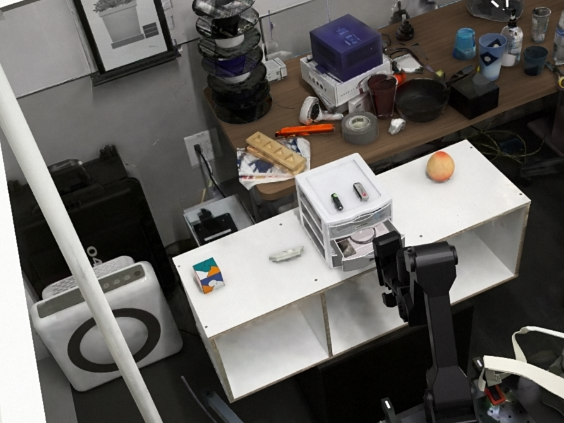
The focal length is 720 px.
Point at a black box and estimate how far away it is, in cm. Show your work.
Position in the image: (478, 89)
Edge pixels: (451, 106), (497, 85)
Size in the image = √((497 - 451)² + (106 - 85)²) = 51 px
True size ≈ 15.0 cm
Distance from the camera = focal length × true size / size in the image = 720 × 15.0 / 51 = 211.8 cm
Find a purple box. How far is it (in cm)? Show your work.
Position in the image: (352, 45)
Edge pixels: (315, 62), (379, 32)
Size in the image = √((379 - 315)² + (62 - 32)²) = 71 px
True size ≈ 23.1 cm
Distance from the camera = focal length × true size / size in the image = 720 × 23.1 / 71 = 234.3 cm
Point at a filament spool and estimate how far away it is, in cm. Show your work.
Position in the image: (222, 49)
Edge pixels: (198, 47), (260, 36)
Size in the image = √((260 - 198)² + (47 - 36)²) = 63 px
True size ≈ 20.2 cm
Distance from the camera = focal length × true size / size in the image = 720 × 20.2 / 63 = 230.9 cm
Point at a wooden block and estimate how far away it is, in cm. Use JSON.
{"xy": [285, 161], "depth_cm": 219.7}
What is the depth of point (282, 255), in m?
1.862
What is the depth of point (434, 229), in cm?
187.2
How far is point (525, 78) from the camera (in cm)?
235.2
